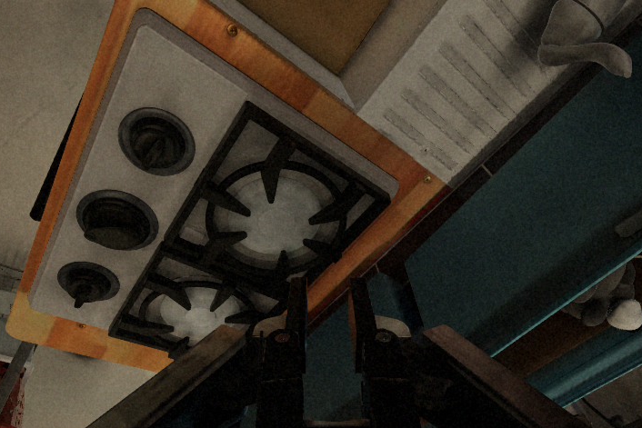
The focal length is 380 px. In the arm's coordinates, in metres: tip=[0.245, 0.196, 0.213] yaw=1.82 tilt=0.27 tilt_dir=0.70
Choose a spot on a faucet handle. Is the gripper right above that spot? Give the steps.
Faucet handle: at (580, 24)
Spot straight below the gripper: (299, 148)
Offset right in the image: about 0.153 m
Offset up in the image: about 0.082 m
Image right, in the arm's axes = (cos(yaw), sin(yaw)) = (cos(1.82), sin(1.82)) = (-0.247, 0.969)
Image up, in the arm's axes = (-sin(yaw), cos(yaw)) = (-0.969, -0.247)
Move = offset right * image right + offset up * image up = 0.153 * (-0.247, 0.969) + 0.082 * (-0.969, -0.247) = (-0.117, 0.128) m
New position = tip + move = (0.245, 0.196) + (-0.117, 0.128) = (0.128, 0.324) m
Distance to move = sqrt((-0.117)^2 + 0.128^2) = 0.173 m
Lined up (within 0.02 m)? 0.173 >= 0.02, so no
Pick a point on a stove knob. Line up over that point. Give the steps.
Stove knob: at (152, 134)
Spot straight below the gripper: (299, 148)
Offset right in the image: about -0.096 m
Offset up in the image: about 0.020 m
Image right, in the arm's axes = (cos(yaw), sin(yaw)) = (cos(1.82), sin(1.82)) = (-0.247, 0.969)
Image up, in the arm's axes = (-sin(yaw), cos(yaw)) = (-0.969, -0.247)
Move = offset right * image right + offset up * image up = -0.096 * (-0.247, 0.969) + 0.020 * (-0.969, -0.247) = (0.004, -0.098) m
New position = tip + move = (0.245, 0.196) + (0.004, -0.098) = (0.249, 0.098) m
Distance to move = sqrt(0.004^2 + (-0.098)^2) = 0.098 m
Already lined up (within 0.02 m)? 0.098 >= 0.02, so no
